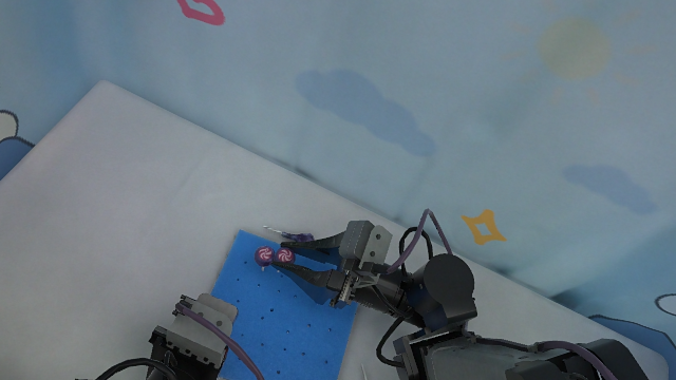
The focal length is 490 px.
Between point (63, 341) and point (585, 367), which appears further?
point (63, 341)

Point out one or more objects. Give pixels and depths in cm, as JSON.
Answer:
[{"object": "purple lollipop", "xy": [305, 236], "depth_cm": 70.7}]

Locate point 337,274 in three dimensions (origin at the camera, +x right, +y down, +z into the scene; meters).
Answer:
(-0.001, 0.094, 0.539)

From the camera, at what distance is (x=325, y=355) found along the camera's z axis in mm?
648

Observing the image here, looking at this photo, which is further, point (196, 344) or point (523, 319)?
point (523, 319)

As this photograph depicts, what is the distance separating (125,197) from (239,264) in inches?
7.70

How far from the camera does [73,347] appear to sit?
0.607 m

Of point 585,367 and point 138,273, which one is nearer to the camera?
point 585,367

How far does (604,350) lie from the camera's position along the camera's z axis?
1.177 feet

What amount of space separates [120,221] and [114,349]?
0.177m

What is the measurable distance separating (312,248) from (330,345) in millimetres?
149

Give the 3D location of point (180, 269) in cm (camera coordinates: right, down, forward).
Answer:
(-21.8, 11.0, 67.6)

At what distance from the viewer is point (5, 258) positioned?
64.1 centimetres

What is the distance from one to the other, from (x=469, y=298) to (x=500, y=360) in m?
0.098

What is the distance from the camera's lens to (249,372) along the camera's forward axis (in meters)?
0.621

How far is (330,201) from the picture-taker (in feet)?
2.522

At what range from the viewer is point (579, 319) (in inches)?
29.67

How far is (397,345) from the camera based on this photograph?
571 millimetres
